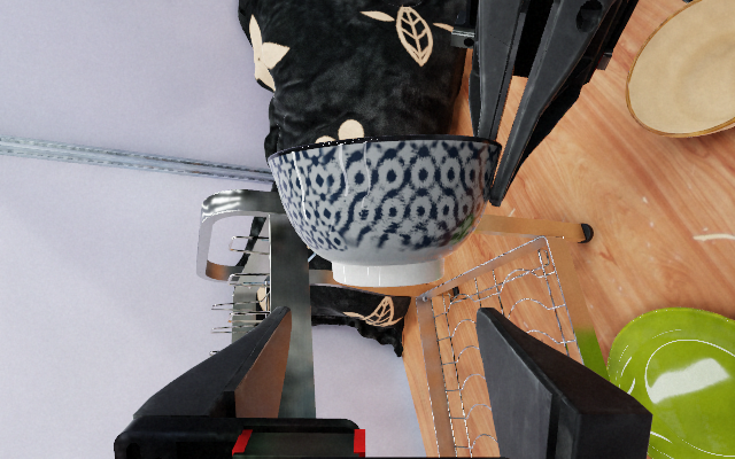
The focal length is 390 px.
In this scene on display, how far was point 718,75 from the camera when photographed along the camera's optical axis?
0.341 metres

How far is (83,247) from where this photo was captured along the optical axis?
2.447ft

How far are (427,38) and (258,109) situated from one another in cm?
41.0

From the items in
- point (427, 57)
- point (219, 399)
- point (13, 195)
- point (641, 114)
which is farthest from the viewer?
point (13, 195)

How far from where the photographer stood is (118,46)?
70.2cm

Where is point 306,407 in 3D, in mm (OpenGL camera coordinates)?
(-41, -119, -260)

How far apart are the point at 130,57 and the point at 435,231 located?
0.798 metres

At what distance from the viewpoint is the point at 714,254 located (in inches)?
13.54

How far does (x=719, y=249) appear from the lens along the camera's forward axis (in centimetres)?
34.1

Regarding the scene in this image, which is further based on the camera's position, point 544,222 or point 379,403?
point 379,403

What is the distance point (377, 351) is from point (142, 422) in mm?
785

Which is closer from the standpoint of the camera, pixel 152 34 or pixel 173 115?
pixel 152 34

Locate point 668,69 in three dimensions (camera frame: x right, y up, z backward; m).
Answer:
(0.278, 0.148, -0.359)

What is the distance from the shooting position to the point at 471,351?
2.060 ft

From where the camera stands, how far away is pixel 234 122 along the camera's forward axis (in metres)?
0.877

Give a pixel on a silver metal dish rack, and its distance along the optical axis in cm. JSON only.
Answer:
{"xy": [289, 271], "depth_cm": 29.4}

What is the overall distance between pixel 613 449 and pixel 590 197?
41.4 cm

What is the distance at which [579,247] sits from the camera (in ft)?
1.525
